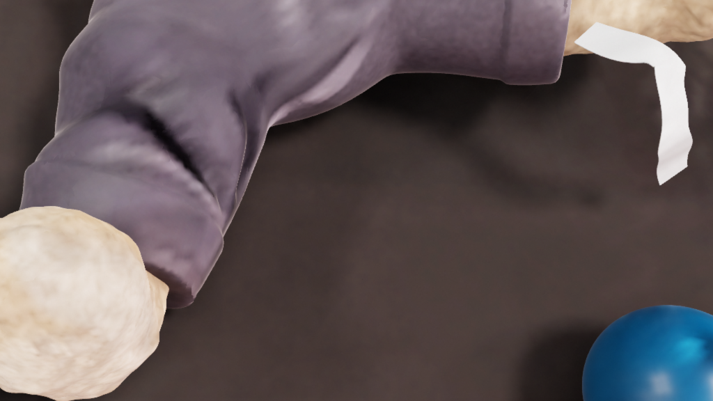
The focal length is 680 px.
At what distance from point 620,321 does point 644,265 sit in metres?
0.065

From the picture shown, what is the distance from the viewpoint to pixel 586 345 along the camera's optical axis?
0.922 ft

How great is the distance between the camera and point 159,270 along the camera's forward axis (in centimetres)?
21.2

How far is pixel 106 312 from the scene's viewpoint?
0.180 metres

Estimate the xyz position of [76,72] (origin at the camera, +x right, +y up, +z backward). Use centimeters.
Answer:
(-9.3, 4.3, -22.7)

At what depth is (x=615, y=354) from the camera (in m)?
0.234

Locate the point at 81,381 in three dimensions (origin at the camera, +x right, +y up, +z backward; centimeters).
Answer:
(-8.1, -5.3, -20.1)

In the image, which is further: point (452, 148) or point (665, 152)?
point (452, 148)

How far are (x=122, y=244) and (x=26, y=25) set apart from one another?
0.573 feet

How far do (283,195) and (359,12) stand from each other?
0.084m

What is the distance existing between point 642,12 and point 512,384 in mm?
154

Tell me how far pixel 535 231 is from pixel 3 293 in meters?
0.213

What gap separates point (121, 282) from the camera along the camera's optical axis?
18.1 cm

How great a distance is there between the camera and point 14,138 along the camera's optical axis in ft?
0.926

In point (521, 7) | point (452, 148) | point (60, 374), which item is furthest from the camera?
point (452, 148)

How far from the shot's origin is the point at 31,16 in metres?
0.310

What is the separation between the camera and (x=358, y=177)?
11.79 inches

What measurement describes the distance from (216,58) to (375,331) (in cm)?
12.1

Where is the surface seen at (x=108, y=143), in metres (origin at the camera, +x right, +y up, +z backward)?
(-0.077, 0.018, -0.211)

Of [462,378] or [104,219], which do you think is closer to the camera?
[104,219]

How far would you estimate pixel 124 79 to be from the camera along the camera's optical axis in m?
0.221

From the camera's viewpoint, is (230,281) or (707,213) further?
(707,213)

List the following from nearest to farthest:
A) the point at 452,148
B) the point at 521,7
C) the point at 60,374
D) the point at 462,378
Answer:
the point at 60,374
the point at 521,7
the point at 462,378
the point at 452,148
